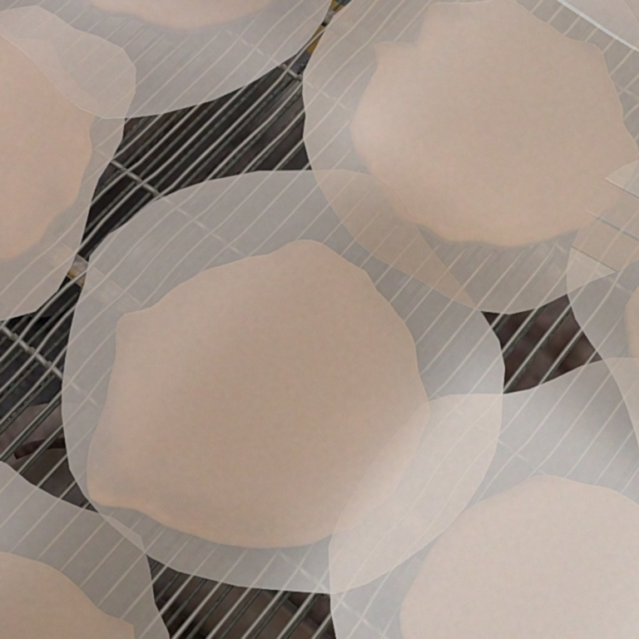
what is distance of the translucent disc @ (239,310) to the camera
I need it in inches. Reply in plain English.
Close to 12.0 in.
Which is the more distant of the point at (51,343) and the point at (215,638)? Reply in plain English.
The point at (51,343) is deeper.
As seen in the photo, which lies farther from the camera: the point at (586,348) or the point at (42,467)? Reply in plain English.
the point at (586,348)
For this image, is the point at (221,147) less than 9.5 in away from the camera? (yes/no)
No.
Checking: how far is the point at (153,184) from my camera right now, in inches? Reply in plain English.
I'd estimate 26.3 in.
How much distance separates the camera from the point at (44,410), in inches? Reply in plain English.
Approximately 12.0 in.
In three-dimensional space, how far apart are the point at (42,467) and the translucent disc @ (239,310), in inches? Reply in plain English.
Somewhere around 8.8 in.
